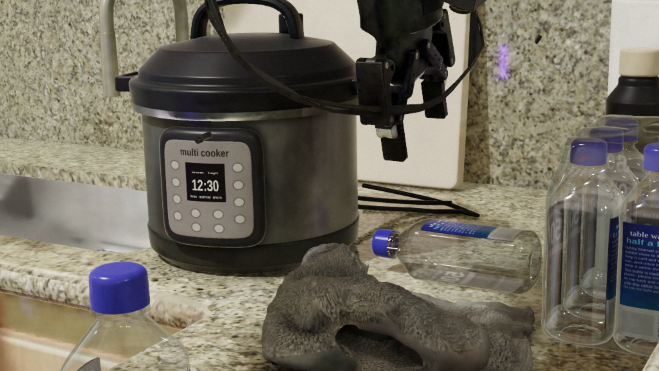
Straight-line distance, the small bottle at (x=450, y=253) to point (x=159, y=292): 12 inches.
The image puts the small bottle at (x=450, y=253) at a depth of 39 inches.
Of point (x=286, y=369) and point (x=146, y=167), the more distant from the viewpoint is point (x=146, y=167).
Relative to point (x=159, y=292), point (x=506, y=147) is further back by 17 inches.
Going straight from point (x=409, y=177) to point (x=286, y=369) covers 27 inches.
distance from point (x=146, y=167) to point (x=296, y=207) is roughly 8 inches
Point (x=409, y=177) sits 57 inches from the camera.
